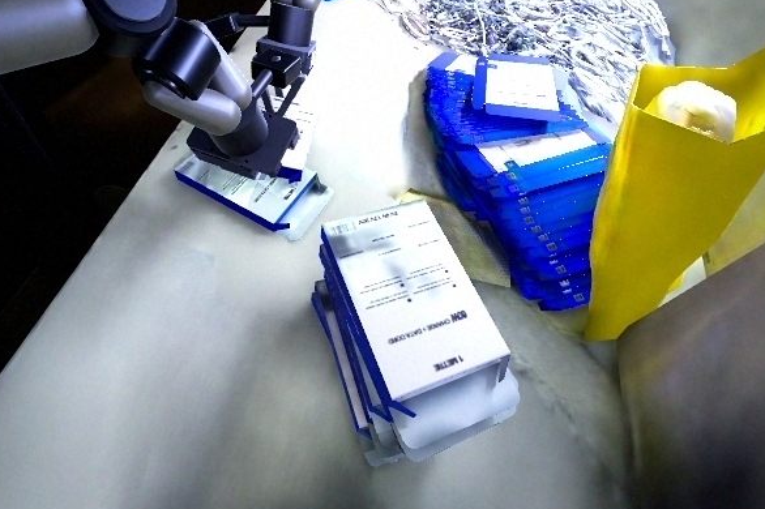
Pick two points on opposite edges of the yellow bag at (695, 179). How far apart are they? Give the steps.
Physical size ≈ 13.6 cm
Edges: (618, 129), (740, 208)
Apparent size = sqrt((740 - 618)^2 + (208 - 129)^2) = 145 px
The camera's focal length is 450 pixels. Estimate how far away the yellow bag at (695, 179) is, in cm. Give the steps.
Depth = focal length * physical size / apparent size = 450 * 13.6 / 145 = 42.2 cm
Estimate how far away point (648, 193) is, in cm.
41.0
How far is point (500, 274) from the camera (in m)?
0.550
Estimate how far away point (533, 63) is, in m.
0.734
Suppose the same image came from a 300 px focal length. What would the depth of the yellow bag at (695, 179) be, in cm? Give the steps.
Depth = focal length * physical size / apparent size = 300 * 13.6 / 145 = 28.1 cm
